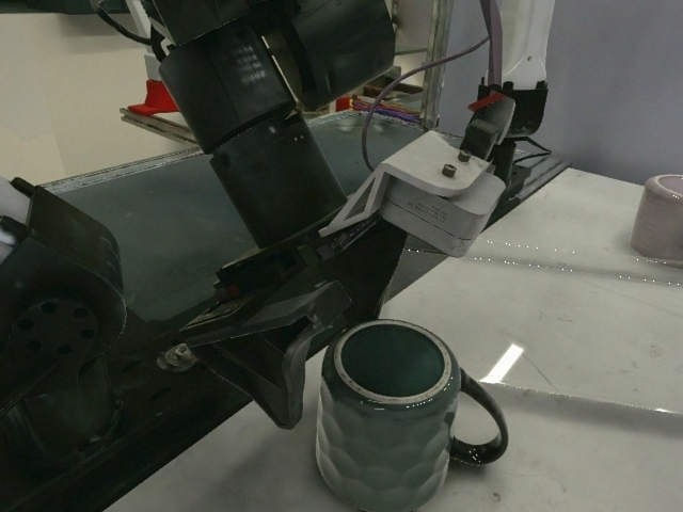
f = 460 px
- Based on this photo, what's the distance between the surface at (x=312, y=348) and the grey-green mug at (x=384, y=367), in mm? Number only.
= 150
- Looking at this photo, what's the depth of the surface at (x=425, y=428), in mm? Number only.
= 253
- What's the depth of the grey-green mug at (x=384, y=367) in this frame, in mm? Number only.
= 274
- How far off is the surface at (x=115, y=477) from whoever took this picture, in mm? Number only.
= 302
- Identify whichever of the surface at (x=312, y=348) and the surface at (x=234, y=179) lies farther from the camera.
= surface at (x=312, y=348)
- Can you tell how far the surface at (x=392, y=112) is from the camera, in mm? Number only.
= 1137
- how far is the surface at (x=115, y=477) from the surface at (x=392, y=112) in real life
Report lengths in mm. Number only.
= 1010
